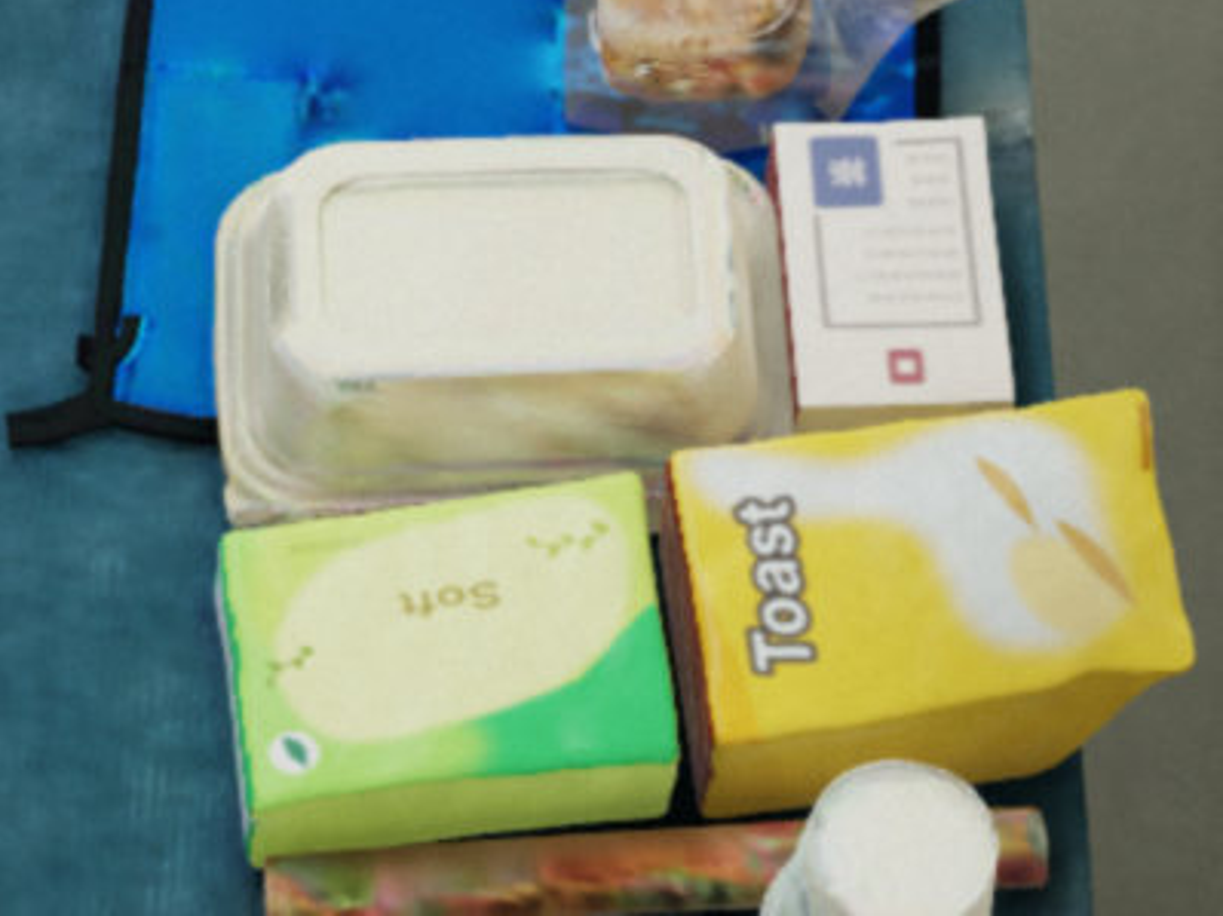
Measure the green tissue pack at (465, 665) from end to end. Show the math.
True size ≈ 13.4 cm
Edge pixels: (229, 695), (664, 641)
Apparent size = sqrt((664 - 229)^2 + (695 - 641)^2) = 438 px
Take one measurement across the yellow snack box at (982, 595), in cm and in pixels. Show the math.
True size ≈ 15.6 cm
Edge pixels: (671, 638), (1173, 569)
Apparent size = sqrt((1173 - 671)^2 + (638 - 569)^2) = 507 px
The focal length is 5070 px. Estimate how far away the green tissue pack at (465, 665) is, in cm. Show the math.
Distance from the camera = focal length * true size / apparent size = 5070 * 13.4 / 438 = 155.1 cm
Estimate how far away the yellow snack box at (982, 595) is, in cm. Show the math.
Distance from the camera = focal length * true size / apparent size = 5070 * 15.6 / 507 = 156.0 cm
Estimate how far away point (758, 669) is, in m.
1.552
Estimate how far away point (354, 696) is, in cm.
154.7
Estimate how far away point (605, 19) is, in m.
1.682
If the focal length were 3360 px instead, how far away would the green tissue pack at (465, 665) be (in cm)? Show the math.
Distance from the camera = focal length * true size / apparent size = 3360 * 13.4 / 438 = 102.8 cm
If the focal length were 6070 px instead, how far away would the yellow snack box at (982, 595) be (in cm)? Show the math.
Distance from the camera = focal length * true size / apparent size = 6070 * 15.6 / 507 = 186.8 cm
